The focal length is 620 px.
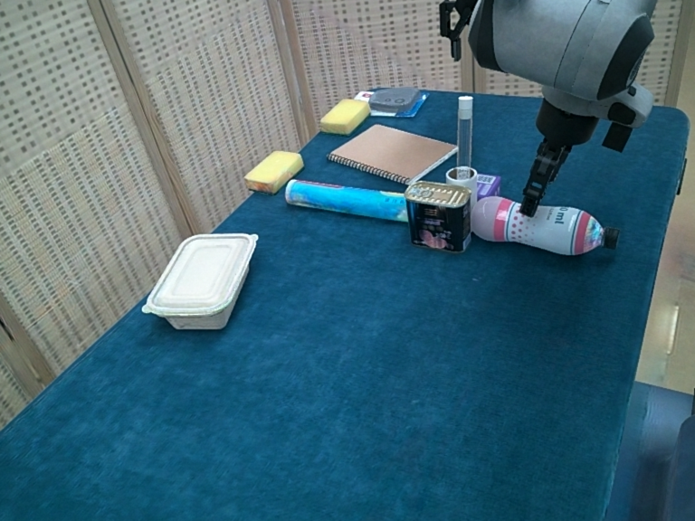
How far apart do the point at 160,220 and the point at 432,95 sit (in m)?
0.711

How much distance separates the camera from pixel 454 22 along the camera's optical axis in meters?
1.603

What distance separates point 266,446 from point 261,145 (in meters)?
1.125

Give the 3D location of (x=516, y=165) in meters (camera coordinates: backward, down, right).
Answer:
(-1.126, -0.174, 0.308)

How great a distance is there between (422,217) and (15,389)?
891mm

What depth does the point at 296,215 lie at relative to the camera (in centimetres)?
109.8

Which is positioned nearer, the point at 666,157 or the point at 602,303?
the point at 602,303

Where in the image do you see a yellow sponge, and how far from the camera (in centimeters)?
(336, 126), 130.5 centimeters

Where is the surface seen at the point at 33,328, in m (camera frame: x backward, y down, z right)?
(-1.251, 0.139, -0.638)

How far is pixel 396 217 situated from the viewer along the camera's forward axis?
1.021m

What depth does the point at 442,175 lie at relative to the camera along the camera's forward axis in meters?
1.136

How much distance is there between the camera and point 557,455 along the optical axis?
0.653m

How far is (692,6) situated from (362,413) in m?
1.350

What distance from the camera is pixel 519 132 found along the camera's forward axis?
1221mm

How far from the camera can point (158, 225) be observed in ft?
4.898

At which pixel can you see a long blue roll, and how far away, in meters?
[364,207], 1.041 meters

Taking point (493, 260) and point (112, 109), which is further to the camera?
point (112, 109)

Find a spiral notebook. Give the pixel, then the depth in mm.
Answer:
[408,154], 1197 mm

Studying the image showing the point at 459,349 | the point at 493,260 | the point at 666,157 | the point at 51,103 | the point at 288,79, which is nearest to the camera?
the point at 459,349

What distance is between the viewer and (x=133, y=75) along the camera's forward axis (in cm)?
133.4
